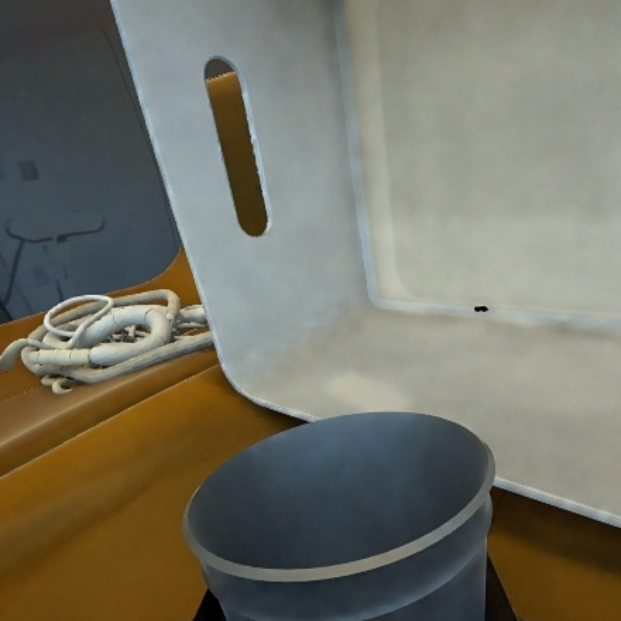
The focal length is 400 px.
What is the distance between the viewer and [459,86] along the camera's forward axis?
0.263 m

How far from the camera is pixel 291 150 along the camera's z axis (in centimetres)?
29.2

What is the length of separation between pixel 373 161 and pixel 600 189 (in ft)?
0.526

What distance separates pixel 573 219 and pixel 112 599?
1.014 ft

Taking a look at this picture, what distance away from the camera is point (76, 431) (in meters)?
0.258

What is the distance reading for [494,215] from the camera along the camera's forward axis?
0.272m

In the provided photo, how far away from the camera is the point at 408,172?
0.304 meters

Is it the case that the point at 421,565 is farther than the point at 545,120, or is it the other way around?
the point at 545,120

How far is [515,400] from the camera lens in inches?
7.88

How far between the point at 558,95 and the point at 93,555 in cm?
33.2

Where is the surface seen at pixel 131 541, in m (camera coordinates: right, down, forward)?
(-0.077, 0.103, 0.179)

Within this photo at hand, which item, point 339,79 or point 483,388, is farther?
point 339,79

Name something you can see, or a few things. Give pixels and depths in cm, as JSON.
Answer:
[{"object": "thick white rope", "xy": [102, 328], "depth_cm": 45.3}]

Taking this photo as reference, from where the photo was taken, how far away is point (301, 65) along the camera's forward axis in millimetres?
291

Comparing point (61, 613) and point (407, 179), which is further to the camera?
point (407, 179)

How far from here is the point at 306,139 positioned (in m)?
0.301

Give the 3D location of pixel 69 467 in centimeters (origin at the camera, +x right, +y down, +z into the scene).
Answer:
(-11.9, 8.1, 21.3)

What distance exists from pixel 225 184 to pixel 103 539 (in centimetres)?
19.7
